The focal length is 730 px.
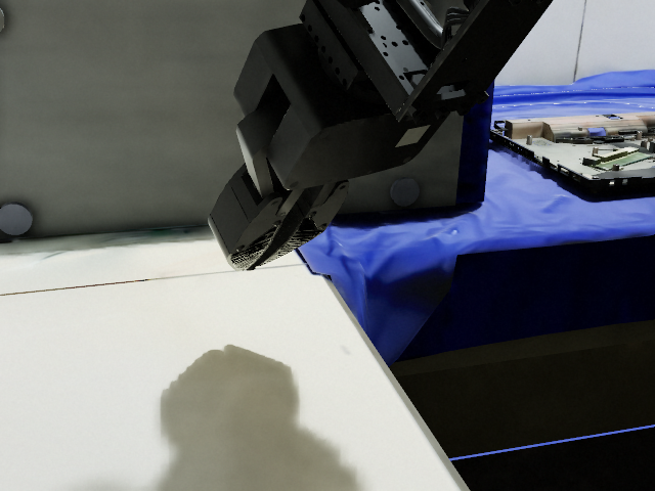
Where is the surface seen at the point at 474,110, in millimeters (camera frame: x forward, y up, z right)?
(667, 122, 134)

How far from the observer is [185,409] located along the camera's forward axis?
0.393 m

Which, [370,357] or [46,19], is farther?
[46,19]

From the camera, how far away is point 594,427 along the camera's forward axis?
154.3cm

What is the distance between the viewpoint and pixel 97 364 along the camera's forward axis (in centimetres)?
43.2

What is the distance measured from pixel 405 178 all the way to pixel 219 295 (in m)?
0.232

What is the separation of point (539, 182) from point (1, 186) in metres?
0.516

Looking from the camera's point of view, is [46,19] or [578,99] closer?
[46,19]

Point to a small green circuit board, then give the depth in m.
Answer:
(617, 154), 0.821 m

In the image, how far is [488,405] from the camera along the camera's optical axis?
4.739 ft

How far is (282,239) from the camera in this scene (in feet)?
1.375

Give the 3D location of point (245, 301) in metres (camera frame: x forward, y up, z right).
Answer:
(0.510, -0.039, -0.057)

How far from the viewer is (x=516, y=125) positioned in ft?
2.978

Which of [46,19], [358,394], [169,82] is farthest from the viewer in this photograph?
[169,82]

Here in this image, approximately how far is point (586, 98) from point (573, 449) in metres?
0.746

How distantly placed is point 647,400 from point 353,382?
52.58 inches

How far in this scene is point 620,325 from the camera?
69.7 centimetres

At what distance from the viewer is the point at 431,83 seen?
0.266m
